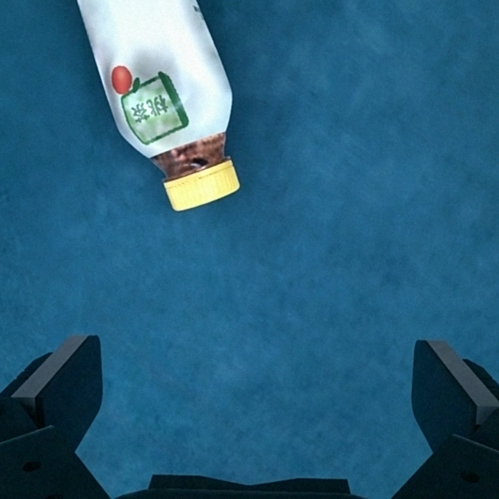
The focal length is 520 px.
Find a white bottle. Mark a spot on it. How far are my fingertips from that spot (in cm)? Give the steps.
Where the fingertips would meet: at (255, 360), depth ≈ 14.9 cm
White bottle: at (125, 34), depth ≈ 25.7 cm
Forward = object depth - fingertip depth = 25.7 - 14.9 = 10.8 cm
Right of the fingertips ≈ -6.2 cm
Down from the fingertips ≈ -13.4 cm
Straight-line distance = √(forward² + right² + down²) = √(10.8² + (-6.2)² + (-13.4)²) = 18.3 cm
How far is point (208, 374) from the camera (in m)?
0.359
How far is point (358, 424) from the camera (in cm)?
36.5
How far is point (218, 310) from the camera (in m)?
0.350
